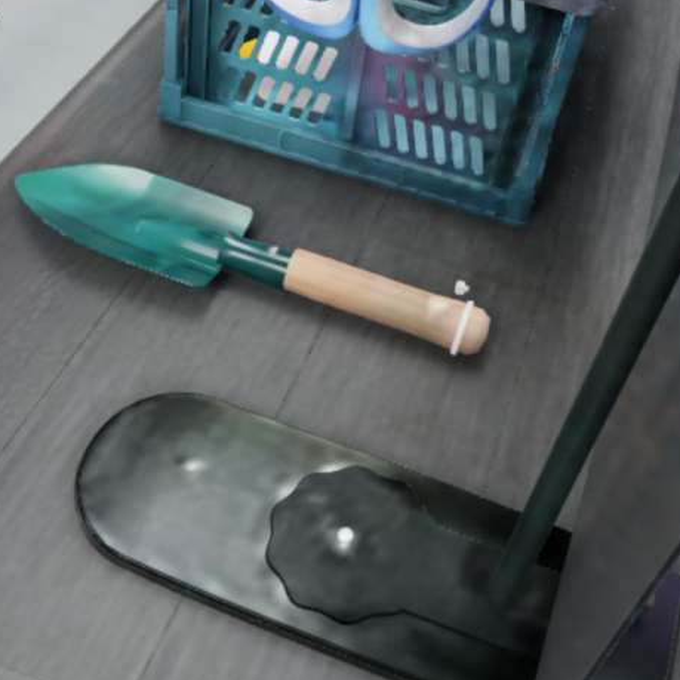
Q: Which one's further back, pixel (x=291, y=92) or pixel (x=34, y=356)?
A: Pixel (x=291, y=92).
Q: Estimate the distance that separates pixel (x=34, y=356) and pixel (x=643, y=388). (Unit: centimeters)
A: About 23.4 cm.
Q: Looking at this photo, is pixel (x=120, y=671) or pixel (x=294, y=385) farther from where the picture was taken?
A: Pixel (x=294, y=385).
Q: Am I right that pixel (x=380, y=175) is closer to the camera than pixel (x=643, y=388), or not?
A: No.
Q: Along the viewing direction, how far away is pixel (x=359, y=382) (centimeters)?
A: About 43.4 cm.
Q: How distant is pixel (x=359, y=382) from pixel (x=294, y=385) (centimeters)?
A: About 2.7 cm.
